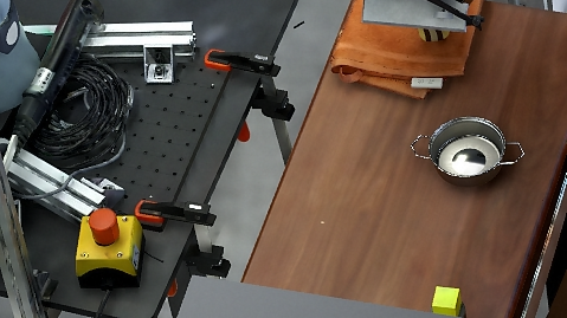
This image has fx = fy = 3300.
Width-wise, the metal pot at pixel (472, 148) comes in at 0.1 meters.
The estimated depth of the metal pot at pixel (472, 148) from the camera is 4.3 meters.
